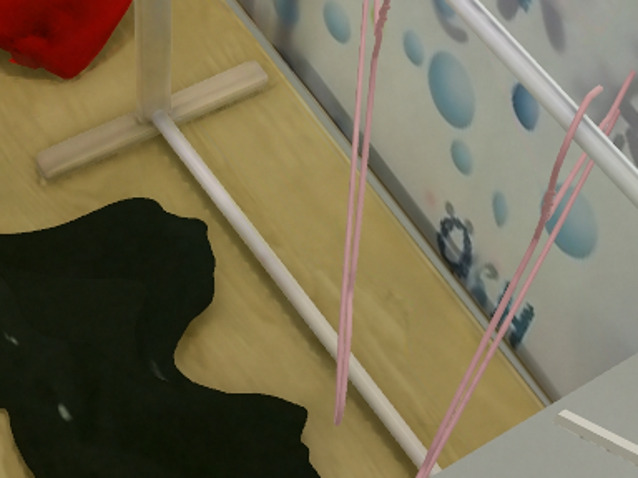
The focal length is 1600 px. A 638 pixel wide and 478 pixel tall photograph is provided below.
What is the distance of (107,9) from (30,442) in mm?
399

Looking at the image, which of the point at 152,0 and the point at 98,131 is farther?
the point at 98,131

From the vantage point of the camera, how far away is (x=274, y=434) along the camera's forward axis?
1.167 meters

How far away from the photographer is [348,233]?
39.66 inches

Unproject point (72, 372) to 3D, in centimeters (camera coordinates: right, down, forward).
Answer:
(-18.0, 9.8, 117.5)

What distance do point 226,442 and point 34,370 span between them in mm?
152

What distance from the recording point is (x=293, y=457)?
1161 millimetres

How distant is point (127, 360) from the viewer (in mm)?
1184

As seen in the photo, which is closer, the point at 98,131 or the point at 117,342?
the point at 117,342

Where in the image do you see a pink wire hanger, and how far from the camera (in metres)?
(424, 470), 0.884 metres

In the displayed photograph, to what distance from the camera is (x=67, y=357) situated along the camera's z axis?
3.868 ft

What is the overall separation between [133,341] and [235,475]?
0.429 ft

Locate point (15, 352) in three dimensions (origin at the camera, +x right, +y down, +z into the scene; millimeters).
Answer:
(-223, 84, 1183)

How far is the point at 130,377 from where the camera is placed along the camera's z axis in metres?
1.176

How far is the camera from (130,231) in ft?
4.097

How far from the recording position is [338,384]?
962mm

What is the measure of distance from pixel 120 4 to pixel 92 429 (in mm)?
394

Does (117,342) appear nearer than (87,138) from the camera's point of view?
Yes
